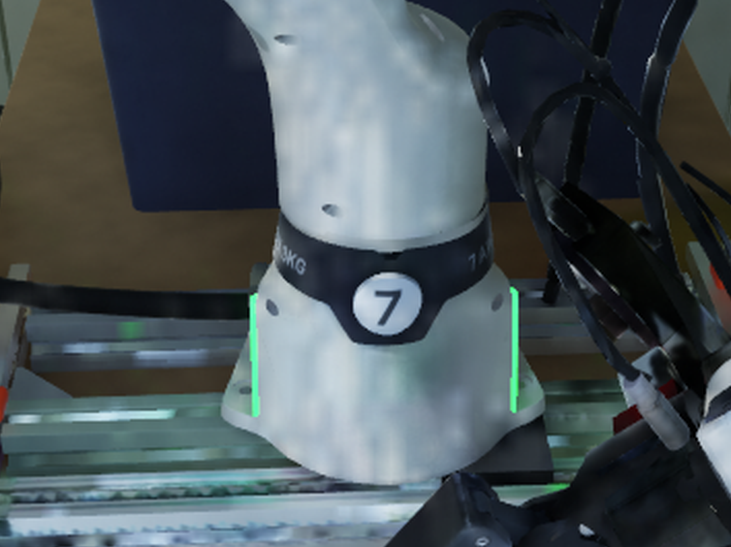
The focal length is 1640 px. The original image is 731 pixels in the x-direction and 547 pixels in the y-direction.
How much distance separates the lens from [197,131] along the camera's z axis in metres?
1.215

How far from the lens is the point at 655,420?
1.776 ft

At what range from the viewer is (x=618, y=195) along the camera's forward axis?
1.260 meters

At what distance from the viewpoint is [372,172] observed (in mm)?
814

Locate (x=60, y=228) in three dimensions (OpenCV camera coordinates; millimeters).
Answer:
(-228, -34, 1234)

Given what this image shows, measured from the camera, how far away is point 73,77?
1469 mm

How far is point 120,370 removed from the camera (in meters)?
1.069

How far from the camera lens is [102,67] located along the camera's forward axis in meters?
1.488

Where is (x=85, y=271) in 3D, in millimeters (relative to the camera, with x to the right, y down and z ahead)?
(-201, -1, 1179)

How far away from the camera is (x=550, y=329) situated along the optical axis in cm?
107.9

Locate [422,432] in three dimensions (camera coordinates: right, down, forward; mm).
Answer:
(31, 86, 889)

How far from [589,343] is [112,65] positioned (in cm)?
39.7

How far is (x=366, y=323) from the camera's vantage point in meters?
0.851
